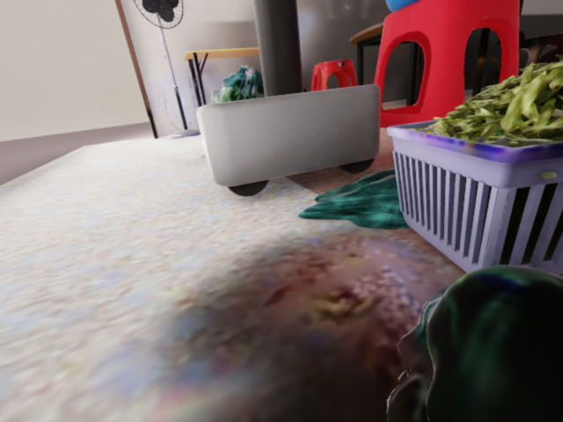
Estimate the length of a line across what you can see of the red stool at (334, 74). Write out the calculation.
True span ≈ 36.2 cm
Edges: (312, 77), (355, 72)
Apparent span = √((355 − 312)² + (77 − 72)²) = 43 px
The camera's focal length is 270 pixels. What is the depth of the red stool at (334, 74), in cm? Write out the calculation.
Depth = focal length × true span / apparent span = 270 × 36.2 / 43 = 227.3 cm
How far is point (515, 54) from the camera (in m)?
0.761
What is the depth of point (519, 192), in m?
0.310
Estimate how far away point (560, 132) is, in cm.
30.0
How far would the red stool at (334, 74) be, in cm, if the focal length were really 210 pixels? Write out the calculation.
Depth = focal length × true span / apparent span = 210 × 36.2 / 43 = 176.8 cm
